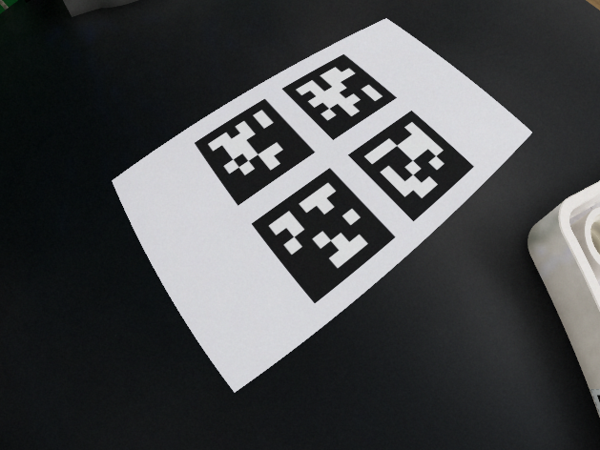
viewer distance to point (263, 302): 0.157 metres.
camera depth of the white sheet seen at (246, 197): 0.177 metres.
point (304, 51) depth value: 0.212 metres.
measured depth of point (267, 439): 0.136 metres.
